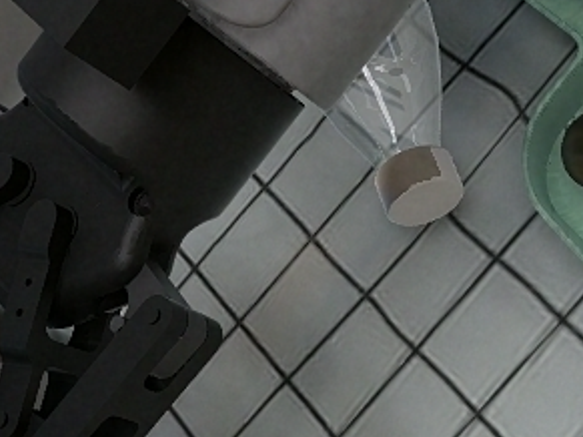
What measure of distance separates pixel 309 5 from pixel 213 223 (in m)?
0.249

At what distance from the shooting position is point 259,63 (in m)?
0.377

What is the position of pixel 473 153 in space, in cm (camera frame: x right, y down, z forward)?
(7.4, -2.6, 53.8)

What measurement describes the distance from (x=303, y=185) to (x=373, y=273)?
5.9 centimetres

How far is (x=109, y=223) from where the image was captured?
38.1 cm

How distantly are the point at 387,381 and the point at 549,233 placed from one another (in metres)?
0.087

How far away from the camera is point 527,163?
0.495 m

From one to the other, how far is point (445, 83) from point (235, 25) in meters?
0.218

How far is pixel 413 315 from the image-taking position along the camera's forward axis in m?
0.528

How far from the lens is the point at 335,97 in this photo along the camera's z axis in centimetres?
39.2

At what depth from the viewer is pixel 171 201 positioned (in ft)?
1.237

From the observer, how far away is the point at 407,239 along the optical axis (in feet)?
1.772

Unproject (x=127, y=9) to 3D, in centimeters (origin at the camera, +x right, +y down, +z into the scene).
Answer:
(-3.9, -5.0, 31.9)

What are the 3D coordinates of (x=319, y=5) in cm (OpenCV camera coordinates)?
(0.8, -5.8, 36.3)

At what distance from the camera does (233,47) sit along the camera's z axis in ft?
1.220

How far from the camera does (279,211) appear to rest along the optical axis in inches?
22.93

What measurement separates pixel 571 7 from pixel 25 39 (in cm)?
47.1

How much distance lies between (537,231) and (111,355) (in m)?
0.210
